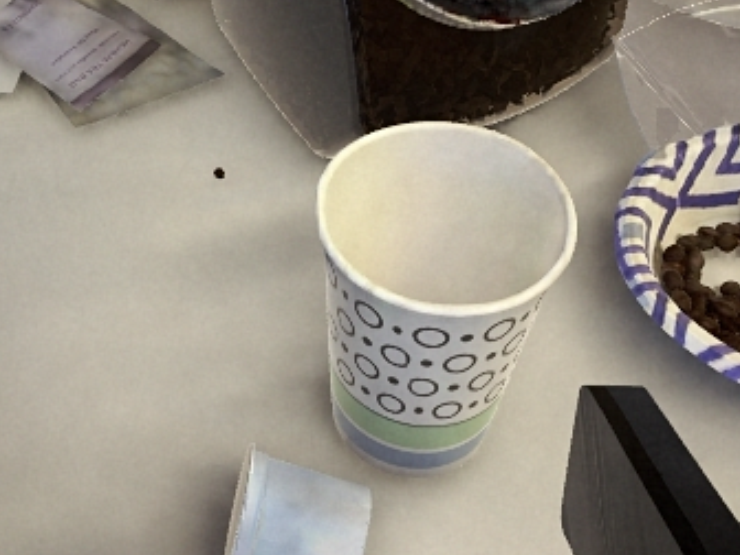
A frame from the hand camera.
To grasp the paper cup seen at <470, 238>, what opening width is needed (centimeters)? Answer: 7.5 centimeters
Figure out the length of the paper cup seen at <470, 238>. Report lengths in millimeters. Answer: 128 millimeters
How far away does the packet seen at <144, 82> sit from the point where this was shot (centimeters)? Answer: 60.0 centimeters
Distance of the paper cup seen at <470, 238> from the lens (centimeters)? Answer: 43.7 centimeters
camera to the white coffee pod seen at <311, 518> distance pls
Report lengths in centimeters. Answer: 39.5 centimeters
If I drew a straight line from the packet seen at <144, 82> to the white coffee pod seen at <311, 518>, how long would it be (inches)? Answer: 11.1 inches
